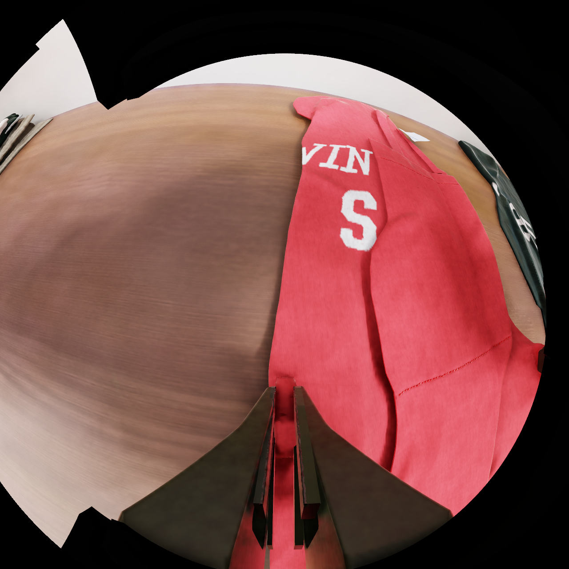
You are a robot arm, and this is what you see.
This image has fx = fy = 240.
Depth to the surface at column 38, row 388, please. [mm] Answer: 79 millimeters
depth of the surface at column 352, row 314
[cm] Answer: 11.4 centimeters
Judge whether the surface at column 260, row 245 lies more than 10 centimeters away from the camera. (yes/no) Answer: Yes
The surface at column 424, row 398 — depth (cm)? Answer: 10.0 centimeters
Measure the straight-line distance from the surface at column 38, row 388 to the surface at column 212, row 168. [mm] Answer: 200 millimeters
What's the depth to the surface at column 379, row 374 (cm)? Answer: 10.8 centimeters
